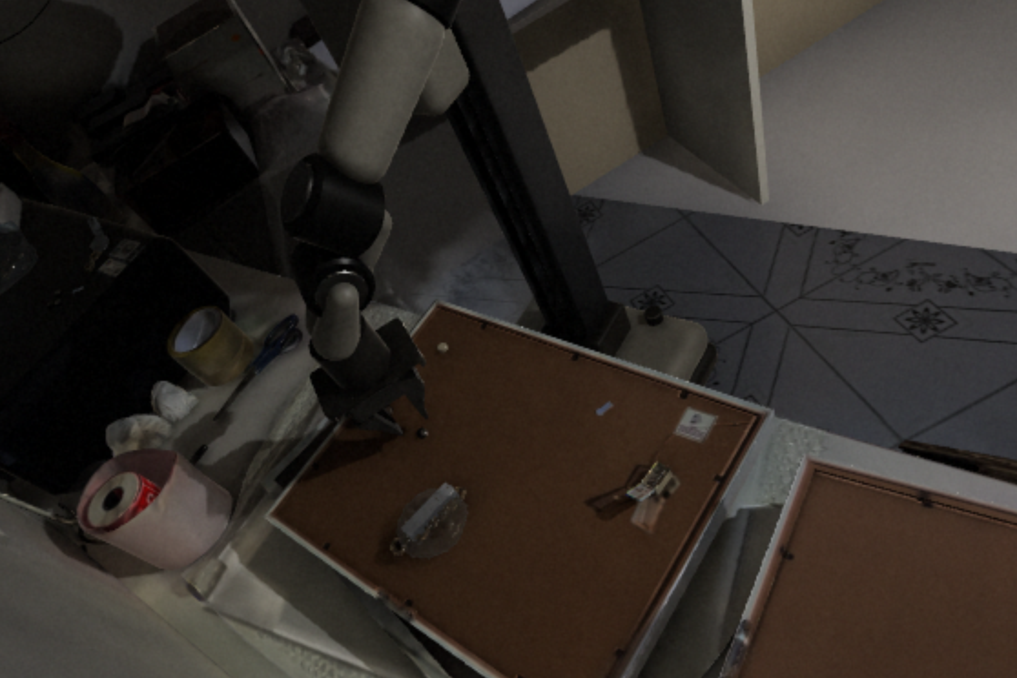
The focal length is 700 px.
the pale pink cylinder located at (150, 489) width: 16.1cm
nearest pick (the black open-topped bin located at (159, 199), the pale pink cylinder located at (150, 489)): the pale pink cylinder
